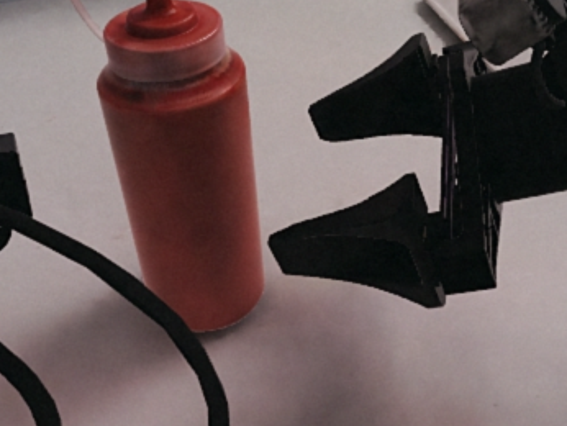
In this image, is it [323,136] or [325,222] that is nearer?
[325,222]

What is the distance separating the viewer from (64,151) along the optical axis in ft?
1.766

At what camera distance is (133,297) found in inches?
4.14

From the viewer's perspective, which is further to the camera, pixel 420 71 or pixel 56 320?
pixel 56 320

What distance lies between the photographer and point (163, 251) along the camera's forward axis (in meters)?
0.349

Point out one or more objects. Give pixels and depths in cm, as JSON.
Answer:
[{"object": "red sauce bottle", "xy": [200, 262], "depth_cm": 35.2}]

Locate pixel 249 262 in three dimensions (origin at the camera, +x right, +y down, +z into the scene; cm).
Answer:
(-1.8, 2.7, 37.4)

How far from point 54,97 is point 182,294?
31.5 centimetres

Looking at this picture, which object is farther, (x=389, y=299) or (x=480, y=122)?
(x=389, y=299)

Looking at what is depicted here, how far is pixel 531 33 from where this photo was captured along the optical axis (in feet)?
0.751

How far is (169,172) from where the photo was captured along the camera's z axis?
31.5 centimetres

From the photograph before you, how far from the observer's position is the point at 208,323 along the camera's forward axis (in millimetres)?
382

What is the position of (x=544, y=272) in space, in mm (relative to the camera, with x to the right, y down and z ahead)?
(155, 35, 417)

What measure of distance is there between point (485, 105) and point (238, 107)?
10.7 centimetres

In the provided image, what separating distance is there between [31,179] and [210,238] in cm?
23.0

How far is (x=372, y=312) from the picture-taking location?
39.9 centimetres

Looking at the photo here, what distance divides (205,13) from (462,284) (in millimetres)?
162

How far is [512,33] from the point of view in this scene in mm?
230
